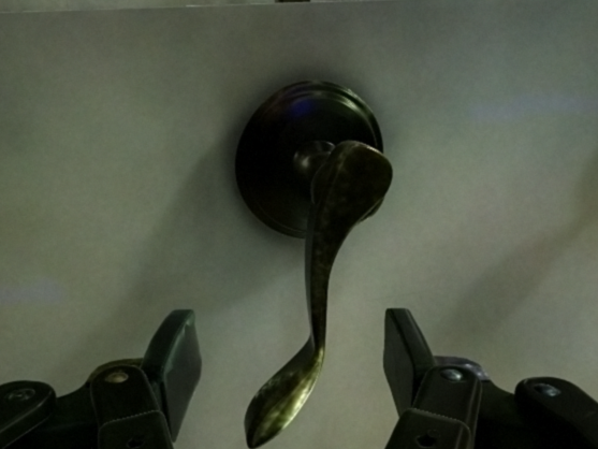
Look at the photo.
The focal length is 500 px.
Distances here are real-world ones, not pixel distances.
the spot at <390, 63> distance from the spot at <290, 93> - 1.9 inches
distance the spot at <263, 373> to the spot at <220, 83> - 5.6 inches
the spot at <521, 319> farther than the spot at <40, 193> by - 3.1 inches
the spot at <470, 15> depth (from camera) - 8.4 inches
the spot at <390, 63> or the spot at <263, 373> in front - The spot at <390, 63>
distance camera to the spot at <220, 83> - 7.9 inches
